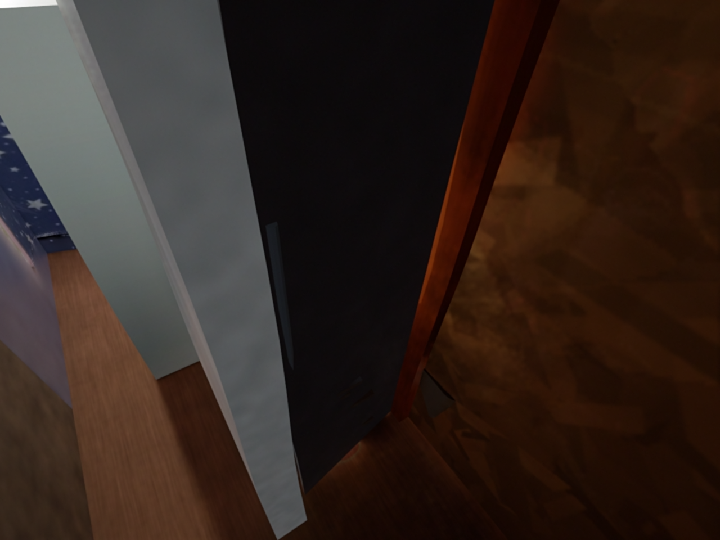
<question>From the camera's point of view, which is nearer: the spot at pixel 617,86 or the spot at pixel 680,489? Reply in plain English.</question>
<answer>Between the spot at pixel 617,86 and the spot at pixel 680,489, the lens is nearest to the spot at pixel 617,86.</answer>
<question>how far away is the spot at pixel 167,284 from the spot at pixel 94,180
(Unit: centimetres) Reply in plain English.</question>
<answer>The distance of the spot at pixel 94,180 from the spot at pixel 167,284 is about 49.1 centimeters.</answer>
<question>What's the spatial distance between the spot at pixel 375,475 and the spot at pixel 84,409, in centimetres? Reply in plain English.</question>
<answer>The vector from the spot at pixel 375,475 to the spot at pixel 84,409 has a length of 128.2 centimeters.</answer>
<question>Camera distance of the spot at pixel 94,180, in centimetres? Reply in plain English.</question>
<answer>The spot at pixel 94,180 appears at a camera distance of 115.7 centimeters.</answer>
